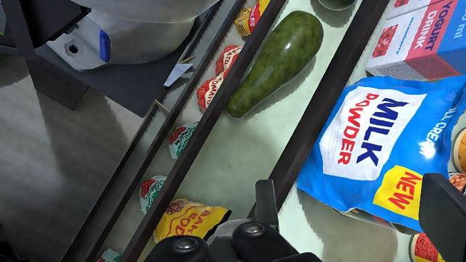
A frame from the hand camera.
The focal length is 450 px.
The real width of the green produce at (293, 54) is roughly 2.4 in.
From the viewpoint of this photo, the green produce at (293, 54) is 24.8 in away.
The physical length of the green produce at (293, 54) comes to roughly 7.4 in.
